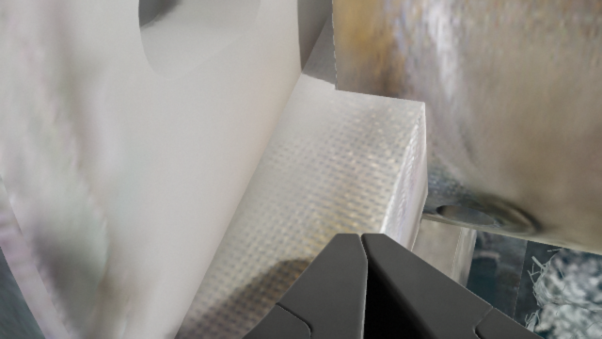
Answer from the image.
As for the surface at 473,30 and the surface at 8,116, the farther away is the surface at 473,30.
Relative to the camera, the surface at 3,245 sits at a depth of 77 millimetres.
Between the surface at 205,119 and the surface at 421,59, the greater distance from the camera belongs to the surface at 421,59.
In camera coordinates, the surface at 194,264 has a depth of 120 millimetres.
